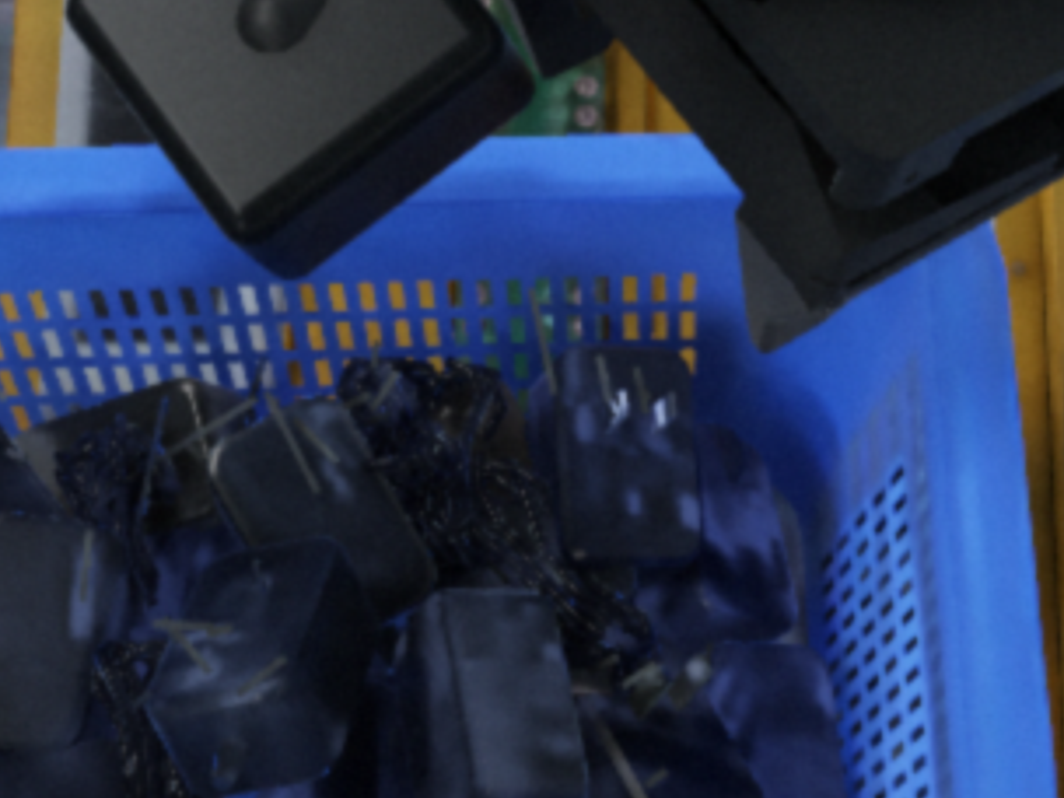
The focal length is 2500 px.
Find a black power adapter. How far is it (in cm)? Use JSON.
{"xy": [631, 463], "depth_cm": 63.4}
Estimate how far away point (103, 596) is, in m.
0.601
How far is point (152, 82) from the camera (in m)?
0.302
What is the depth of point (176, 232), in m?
0.607
